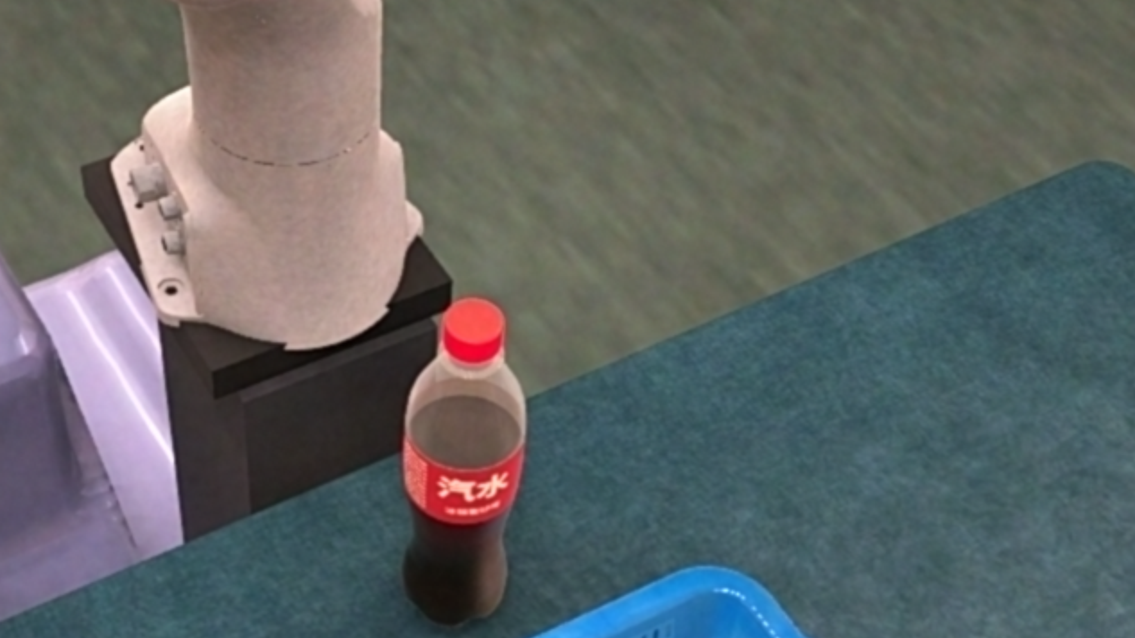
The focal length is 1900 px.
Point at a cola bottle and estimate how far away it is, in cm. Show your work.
Position in the image: (472, 405)
Edges: (405, 479), (516, 492)
Size in the image = sqrt((516 - 405)**2 + (492 - 479)**2) = 112 px
Physical size ~ 5.9 cm
Distance from the camera = focal length * physical size / size in the image = 1900 * 5.9 / 112 = 100.1 cm
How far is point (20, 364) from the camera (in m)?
1.171
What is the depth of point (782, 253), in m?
2.320
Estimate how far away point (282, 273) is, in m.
1.151
